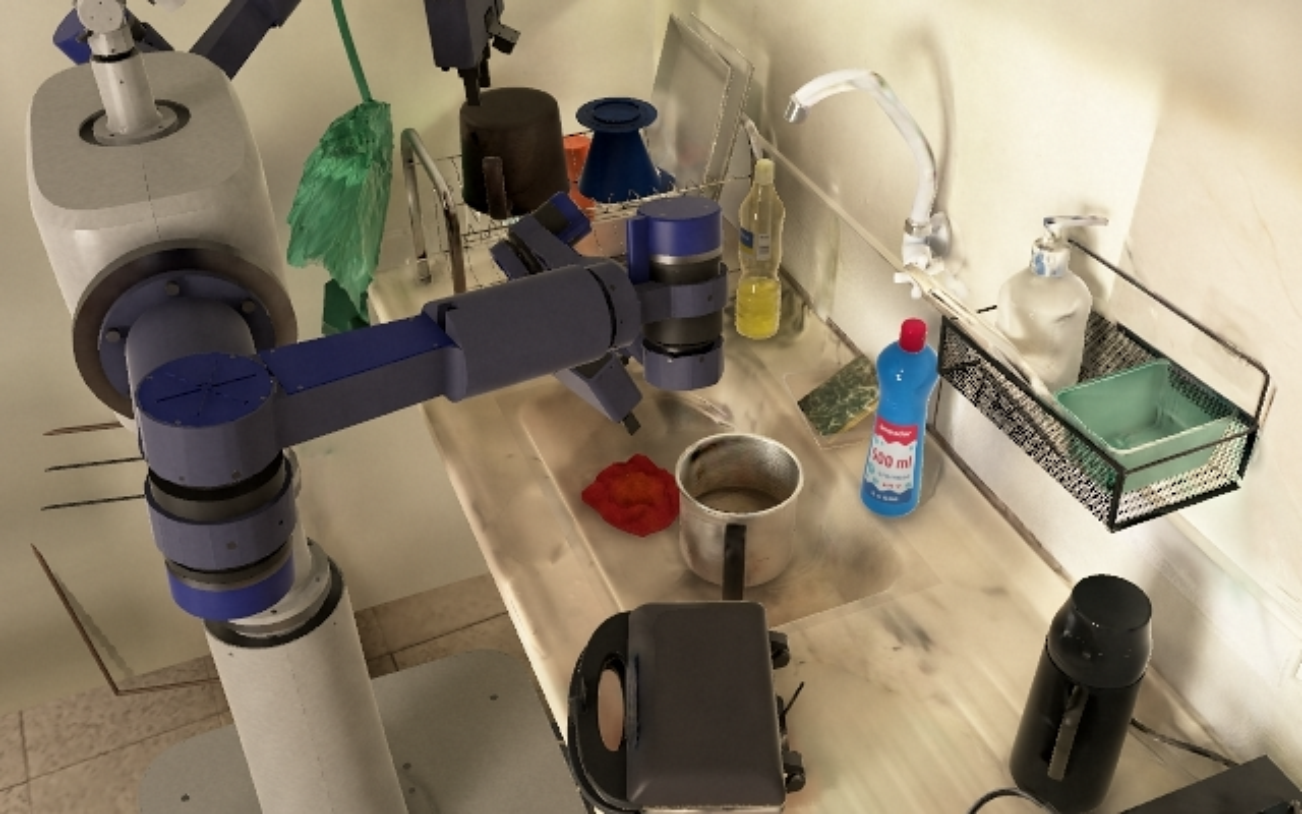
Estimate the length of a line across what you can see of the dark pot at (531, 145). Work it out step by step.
Physical size ≈ 13.4 cm
Opposite edges: (462, 156), (565, 152)
Apparent size = √((565 - 462)² + (156 - 152)²) = 103 px
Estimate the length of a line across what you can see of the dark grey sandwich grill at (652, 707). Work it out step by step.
Physical size ≈ 21.9 cm
Opposite edges: (568, 707), (791, 707)
Apparent size = 791 - 568 = 223 px
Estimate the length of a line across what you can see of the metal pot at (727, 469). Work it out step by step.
Physical size ≈ 13.7 cm
Opposite edges: (679, 515), (795, 515)
Apparent size = 795 - 679 = 116 px
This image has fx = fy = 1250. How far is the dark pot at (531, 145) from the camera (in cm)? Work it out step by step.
Depth = focal length × physical size / apparent size = 1250 × 13.4 / 103 = 162.6 cm
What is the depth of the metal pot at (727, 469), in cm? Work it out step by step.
Depth = focal length × physical size / apparent size = 1250 × 13.7 / 116 = 147.6 cm
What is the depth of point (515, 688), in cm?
194.1
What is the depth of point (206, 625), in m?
1.404
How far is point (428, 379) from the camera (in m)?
0.855
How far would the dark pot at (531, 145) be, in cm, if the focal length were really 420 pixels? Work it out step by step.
Depth = focal length × physical size / apparent size = 420 × 13.4 / 103 = 54.6 cm
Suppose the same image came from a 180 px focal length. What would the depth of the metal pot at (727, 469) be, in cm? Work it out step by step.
Depth = focal length × physical size / apparent size = 180 × 13.7 / 116 = 21.3 cm
